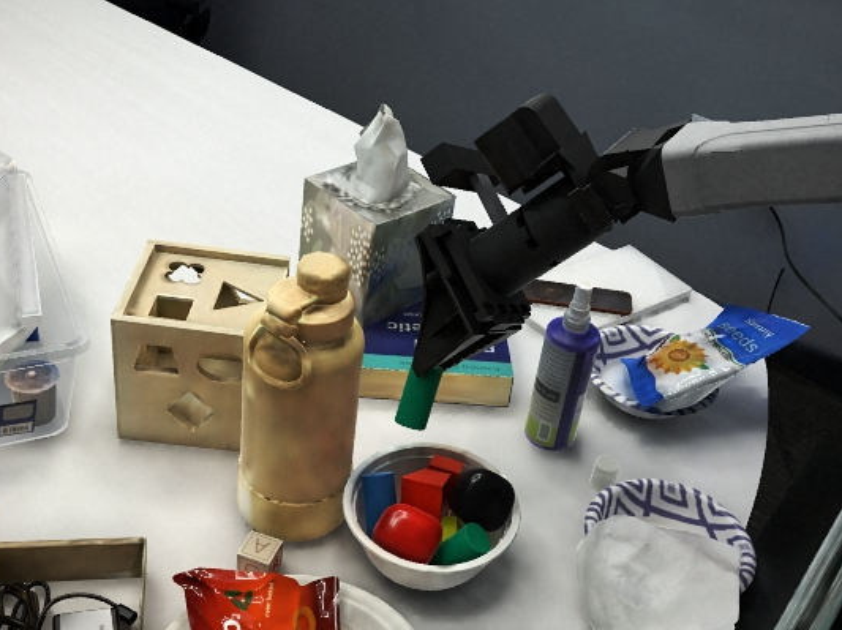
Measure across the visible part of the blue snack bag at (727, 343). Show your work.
Physical size: about 17.8 cm
Opposite edges: (635, 393), (778, 316)
Apparent size = sqrt((778 - 635)^2 + (393 - 316)^2) = 162 px
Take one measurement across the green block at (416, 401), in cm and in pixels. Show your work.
Physical size: about 4.8 cm
Opposite edges: (409, 427), (425, 374)
Apparent size = sqrt((425 - 409)^2 + (427 - 374)^2) = 55 px
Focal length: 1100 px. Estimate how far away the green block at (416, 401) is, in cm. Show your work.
Distance = focal length * physical size / apparent size = 1100 * 4.8 / 55 = 96.0 cm
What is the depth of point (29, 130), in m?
1.513
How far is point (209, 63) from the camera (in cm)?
176.2
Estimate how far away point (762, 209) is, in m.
2.491
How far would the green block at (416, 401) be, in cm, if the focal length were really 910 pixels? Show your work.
Distance = focal length * physical size / apparent size = 910 * 4.8 / 55 = 79.4 cm
